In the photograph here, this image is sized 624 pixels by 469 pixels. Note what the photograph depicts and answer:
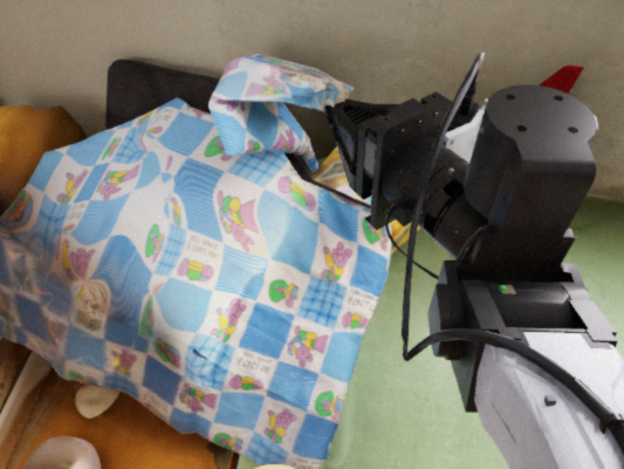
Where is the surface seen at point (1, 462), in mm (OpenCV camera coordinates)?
(-304, 223, 499)

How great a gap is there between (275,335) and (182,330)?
81 millimetres

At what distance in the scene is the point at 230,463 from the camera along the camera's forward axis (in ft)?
1.628

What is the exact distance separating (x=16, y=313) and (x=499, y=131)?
48.0 centimetres

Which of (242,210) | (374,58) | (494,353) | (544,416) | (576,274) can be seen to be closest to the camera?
(544,416)

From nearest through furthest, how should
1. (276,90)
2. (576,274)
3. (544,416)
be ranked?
1. (544,416)
2. (576,274)
3. (276,90)

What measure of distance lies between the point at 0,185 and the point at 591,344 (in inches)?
22.52

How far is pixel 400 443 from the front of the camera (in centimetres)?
48.6

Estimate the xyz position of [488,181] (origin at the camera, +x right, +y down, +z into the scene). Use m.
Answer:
(0.099, -0.030, 0.279)

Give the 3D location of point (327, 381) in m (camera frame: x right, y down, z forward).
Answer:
(0.014, 0.133, 0.456)

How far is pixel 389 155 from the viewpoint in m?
0.355

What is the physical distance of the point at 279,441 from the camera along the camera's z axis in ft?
1.515

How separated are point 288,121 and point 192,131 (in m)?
0.098

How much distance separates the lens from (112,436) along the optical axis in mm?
512

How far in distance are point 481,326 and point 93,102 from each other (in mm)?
606

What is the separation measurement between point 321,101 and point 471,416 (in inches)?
13.39

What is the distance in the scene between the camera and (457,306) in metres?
0.281

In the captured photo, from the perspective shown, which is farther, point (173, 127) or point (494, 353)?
point (173, 127)

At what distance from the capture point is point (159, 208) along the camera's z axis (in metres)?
0.465

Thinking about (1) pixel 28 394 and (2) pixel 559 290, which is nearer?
(2) pixel 559 290

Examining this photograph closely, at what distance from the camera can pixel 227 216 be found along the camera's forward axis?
1.510 feet

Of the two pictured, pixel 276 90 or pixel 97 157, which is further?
pixel 97 157

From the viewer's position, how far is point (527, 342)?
0.779ft
